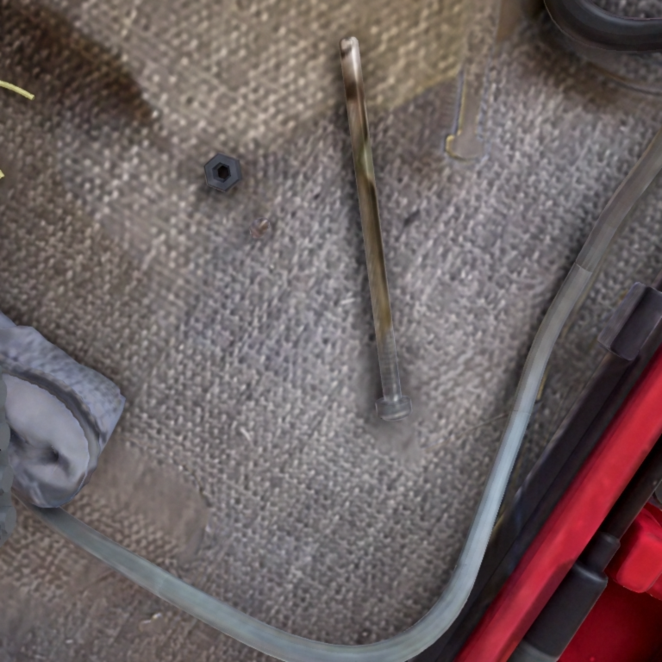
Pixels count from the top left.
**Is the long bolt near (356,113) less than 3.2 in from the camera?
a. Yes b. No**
b. No

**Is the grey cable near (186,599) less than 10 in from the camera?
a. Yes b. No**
a. Yes

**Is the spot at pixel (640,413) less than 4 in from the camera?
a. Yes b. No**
b. No

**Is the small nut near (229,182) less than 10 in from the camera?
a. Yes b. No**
a. Yes

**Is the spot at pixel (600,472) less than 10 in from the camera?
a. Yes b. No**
a. Yes

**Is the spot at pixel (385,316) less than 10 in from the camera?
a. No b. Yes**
b. Yes

